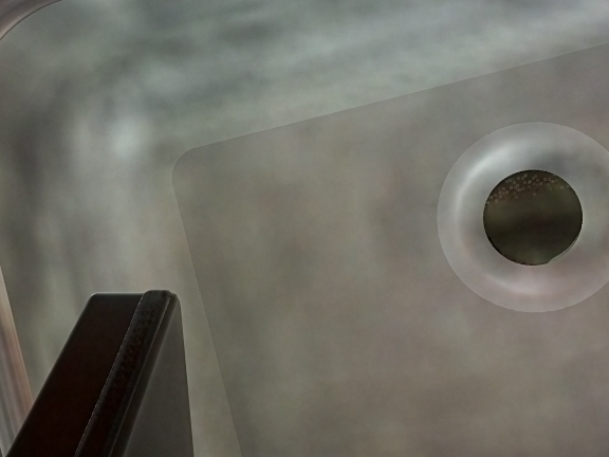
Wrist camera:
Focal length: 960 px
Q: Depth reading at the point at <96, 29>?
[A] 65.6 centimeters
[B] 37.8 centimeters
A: [B]
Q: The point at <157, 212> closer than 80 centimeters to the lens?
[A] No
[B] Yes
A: [B]
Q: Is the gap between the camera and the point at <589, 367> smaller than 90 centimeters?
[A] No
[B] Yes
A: [B]
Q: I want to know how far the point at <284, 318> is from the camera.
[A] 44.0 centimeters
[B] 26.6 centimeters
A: [A]
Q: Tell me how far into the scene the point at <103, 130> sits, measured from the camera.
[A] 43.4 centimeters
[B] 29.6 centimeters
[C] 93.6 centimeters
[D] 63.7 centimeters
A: [A]
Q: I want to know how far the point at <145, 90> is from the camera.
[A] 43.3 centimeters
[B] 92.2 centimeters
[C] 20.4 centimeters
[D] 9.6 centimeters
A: [A]
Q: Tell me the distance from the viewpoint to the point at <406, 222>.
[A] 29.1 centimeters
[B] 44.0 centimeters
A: [B]
